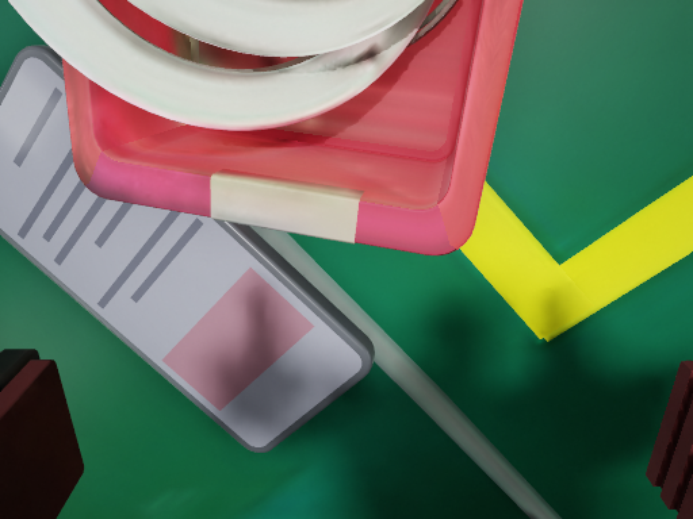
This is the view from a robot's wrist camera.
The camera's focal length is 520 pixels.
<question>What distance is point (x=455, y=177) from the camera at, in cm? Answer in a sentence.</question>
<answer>Point (x=455, y=177) lies at roughly 11 cm from the camera.</answer>
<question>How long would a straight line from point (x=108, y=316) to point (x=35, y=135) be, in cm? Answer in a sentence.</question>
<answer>The direct distance between point (x=108, y=316) and point (x=35, y=135) works out to 7 cm.</answer>
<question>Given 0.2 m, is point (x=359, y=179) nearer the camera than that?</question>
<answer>Yes</answer>
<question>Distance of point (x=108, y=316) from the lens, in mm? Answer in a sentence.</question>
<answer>The camera is separated from point (x=108, y=316) by 198 mm.</answer>
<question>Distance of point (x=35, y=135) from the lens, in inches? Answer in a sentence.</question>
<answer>Point (x=35, y=135) appears at a camera distance of 7 in.</answer>
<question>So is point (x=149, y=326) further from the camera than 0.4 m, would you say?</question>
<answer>No</answer>
